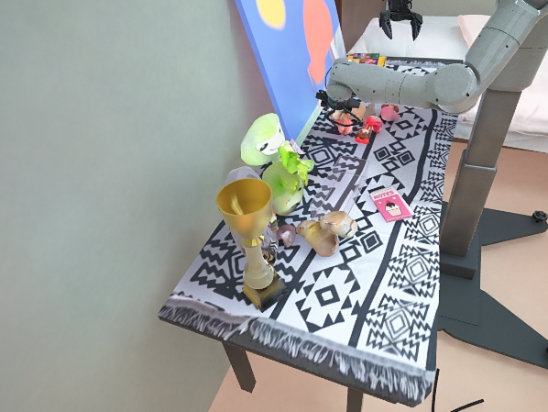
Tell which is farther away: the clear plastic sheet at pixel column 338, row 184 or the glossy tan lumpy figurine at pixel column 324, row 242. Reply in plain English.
The clear plastic sheet, by depth.

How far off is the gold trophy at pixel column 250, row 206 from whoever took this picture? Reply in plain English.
Close to 78.1 centimetres.

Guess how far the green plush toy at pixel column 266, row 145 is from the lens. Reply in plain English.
113.6 centimetres or so.

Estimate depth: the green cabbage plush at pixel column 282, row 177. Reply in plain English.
I'd say 105.6 centimetres.

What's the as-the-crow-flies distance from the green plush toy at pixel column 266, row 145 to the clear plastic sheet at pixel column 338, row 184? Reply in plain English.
Close to 26.2 centimetres.

